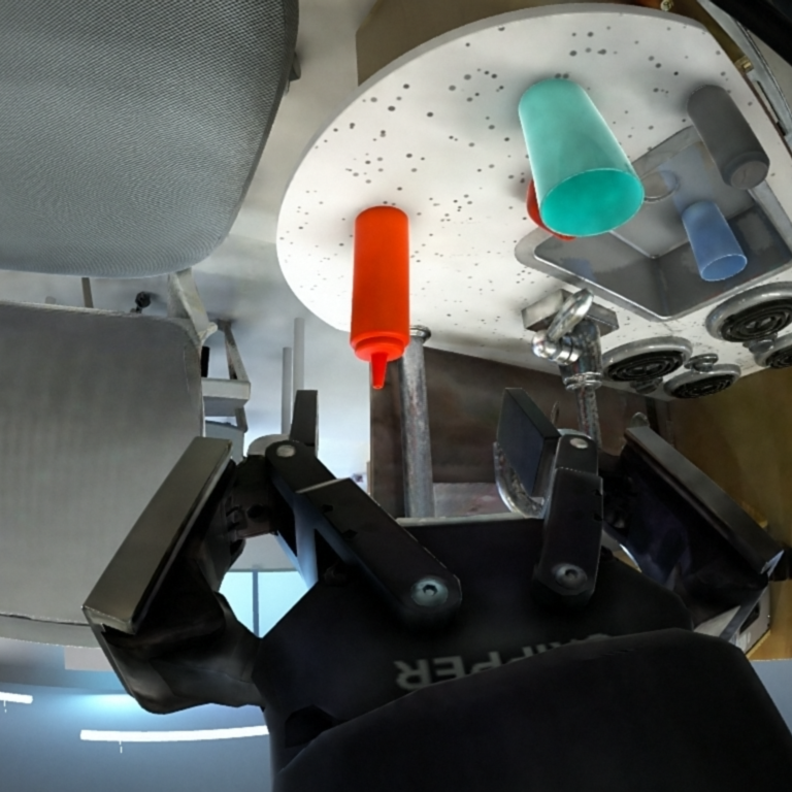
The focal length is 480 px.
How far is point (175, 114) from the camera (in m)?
0.290
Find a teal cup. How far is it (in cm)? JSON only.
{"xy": [585, 183], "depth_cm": 19.8}
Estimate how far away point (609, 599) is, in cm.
7.2
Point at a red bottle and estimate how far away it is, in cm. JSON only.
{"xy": [375, 298], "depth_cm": 26.3}
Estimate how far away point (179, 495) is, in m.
0.094
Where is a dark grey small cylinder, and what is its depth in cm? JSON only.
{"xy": [734, 142], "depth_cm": 14.8}
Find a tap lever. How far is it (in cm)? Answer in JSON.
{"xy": [559, 348], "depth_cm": 38.1}
